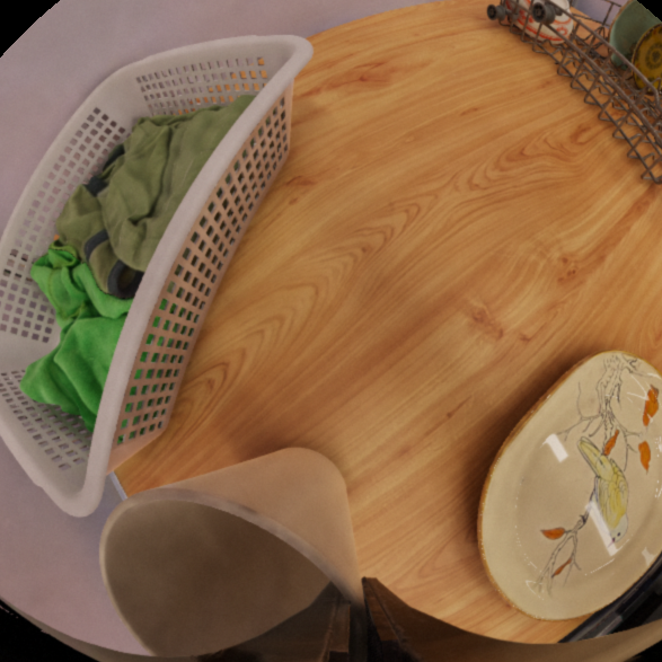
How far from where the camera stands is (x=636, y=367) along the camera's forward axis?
151 millimetres

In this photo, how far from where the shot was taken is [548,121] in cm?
22.7

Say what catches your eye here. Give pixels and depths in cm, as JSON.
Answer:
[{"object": "cream plate", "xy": [554, 485], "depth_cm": 15.9}, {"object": "white basket", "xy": [80, 485], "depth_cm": 13.3}]

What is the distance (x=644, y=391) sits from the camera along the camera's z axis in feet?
0.496

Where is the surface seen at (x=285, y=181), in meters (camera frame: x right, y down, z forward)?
(-0.039, -0.128, 0.250)

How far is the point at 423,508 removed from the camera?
0.595 ft

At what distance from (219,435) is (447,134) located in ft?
1.031

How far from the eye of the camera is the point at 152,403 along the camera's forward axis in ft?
0.612

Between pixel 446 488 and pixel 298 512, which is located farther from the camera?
pixel 446 488

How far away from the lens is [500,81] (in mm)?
247

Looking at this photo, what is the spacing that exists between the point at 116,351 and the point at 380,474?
17.1 cm

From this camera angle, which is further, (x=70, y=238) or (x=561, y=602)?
(x=70, y=238)

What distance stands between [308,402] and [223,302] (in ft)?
0.328

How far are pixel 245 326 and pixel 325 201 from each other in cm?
11.5

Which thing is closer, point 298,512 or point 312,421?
point 298,512

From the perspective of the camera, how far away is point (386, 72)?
0.879 feet

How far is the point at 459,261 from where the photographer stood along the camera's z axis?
0.212 metres

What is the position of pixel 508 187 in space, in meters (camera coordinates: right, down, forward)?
(0.143, -0.122, 0.218)
